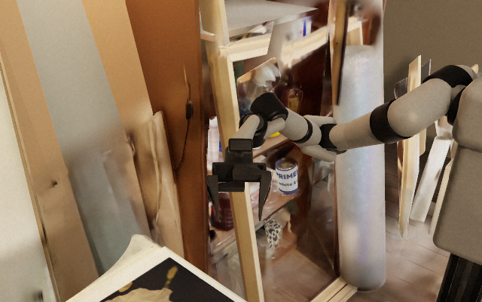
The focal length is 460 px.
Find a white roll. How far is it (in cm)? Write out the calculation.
Location: (367, 171)
Edges: (337, 217), (384, 217)
Size in pixels = 384 - 337 = 47 px
True size ~ 18.4 cm
Distance from the camera = focal length * true size / size in pixels = 460 * 18.4 / 47 = 180.1 cm
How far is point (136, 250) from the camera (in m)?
0.743
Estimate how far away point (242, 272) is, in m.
1.520
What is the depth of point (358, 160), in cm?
173.2
